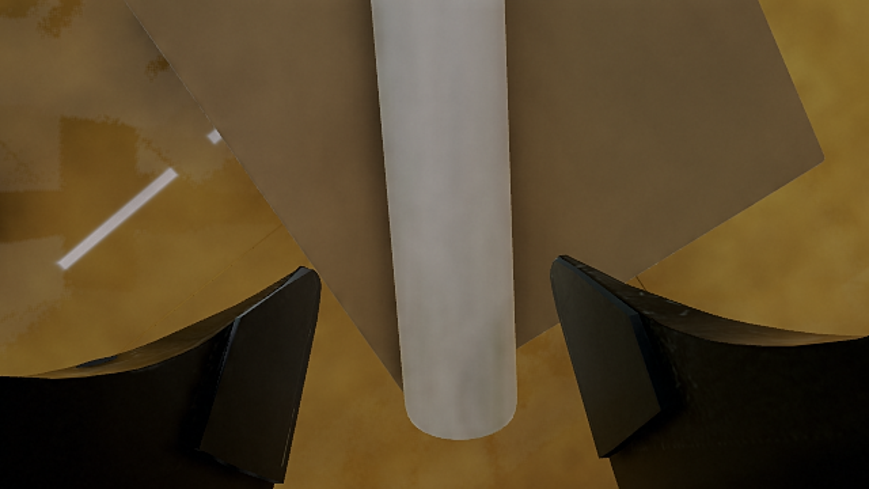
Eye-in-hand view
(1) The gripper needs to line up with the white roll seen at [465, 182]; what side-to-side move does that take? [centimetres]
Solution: 1.6 cm right
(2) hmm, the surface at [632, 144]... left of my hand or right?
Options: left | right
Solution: right
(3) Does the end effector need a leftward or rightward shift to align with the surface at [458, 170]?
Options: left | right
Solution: right
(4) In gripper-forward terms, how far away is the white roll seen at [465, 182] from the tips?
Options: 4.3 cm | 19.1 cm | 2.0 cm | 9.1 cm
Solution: 4.3 cm
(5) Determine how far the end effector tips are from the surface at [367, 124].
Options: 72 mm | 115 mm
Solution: 115 mm
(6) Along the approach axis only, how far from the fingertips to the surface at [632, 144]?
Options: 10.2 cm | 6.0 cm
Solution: 10.2 cm
